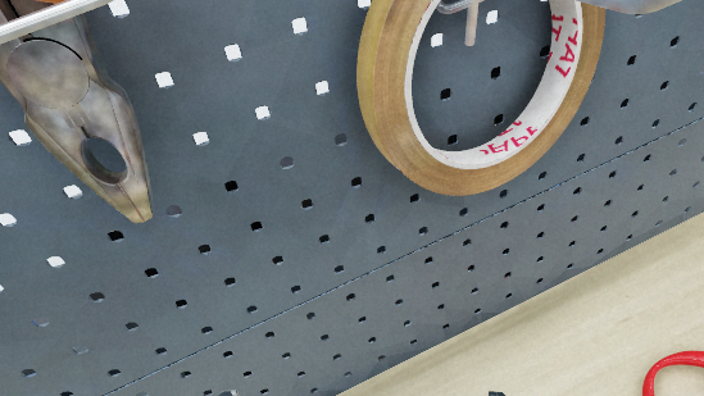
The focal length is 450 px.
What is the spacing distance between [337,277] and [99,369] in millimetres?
126

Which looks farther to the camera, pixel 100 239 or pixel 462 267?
pixel 462 267

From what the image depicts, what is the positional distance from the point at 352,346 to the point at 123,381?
0.128 m

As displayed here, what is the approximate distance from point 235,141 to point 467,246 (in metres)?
0.151

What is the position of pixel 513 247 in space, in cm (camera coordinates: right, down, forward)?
(10.2, 3.2, 27.9)

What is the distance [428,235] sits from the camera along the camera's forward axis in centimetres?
24.7

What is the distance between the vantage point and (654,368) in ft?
0.838

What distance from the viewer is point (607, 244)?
0.313m

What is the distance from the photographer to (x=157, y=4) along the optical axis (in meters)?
0.144

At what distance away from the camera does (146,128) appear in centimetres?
16.6

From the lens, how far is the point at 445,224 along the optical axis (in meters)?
0.246

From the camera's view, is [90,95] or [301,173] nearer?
[90,95]

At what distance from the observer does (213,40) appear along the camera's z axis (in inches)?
6.11

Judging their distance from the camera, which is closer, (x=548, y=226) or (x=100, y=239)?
(x=100, y=239)

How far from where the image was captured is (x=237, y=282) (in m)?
0.223

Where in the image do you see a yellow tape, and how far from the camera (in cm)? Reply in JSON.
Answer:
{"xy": [393, 41], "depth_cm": 14.7}

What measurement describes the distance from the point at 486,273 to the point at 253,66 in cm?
19.8

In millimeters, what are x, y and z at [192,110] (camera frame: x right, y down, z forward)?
(-57, -31, 167)
